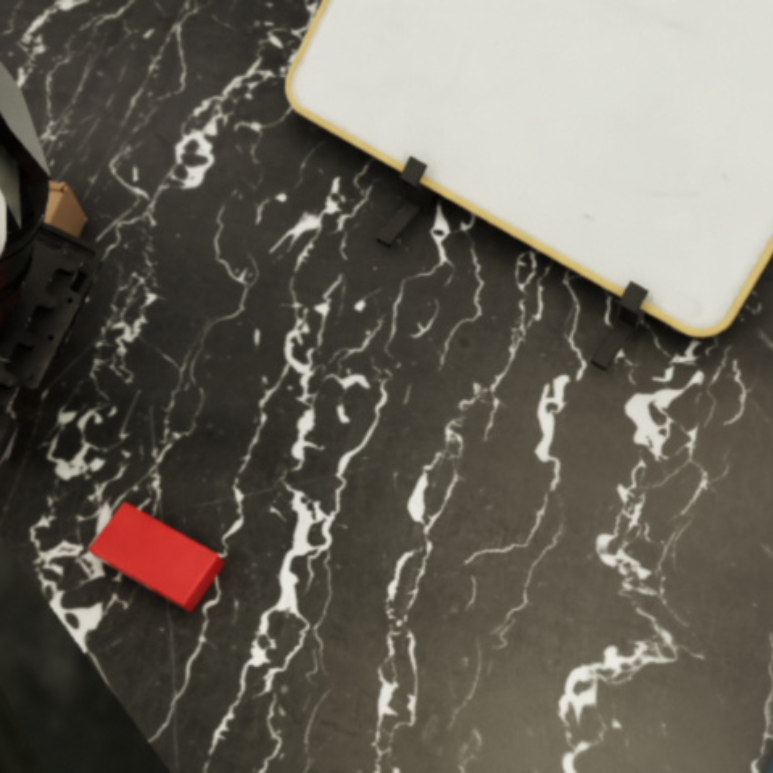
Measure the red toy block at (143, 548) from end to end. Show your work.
Real size ≈ 6.0 cm
Edge pixels: (106, 526), (209, 586)
Size in the image = √((209 − 106)² + (586 − 526)²) = 119 px
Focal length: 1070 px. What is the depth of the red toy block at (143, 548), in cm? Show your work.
Depth = focal length × real size ÷ size in the image = 1070 × 6.0 ÷ 119 = 53.9 cm
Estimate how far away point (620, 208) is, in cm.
57.9
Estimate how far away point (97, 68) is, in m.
0.686
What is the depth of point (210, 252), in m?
0.623
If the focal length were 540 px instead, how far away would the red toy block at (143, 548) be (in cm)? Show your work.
Depth = focal length × real size ÷ size in the image = 540 × 6.0 ÷ 119 = 27.2 cm
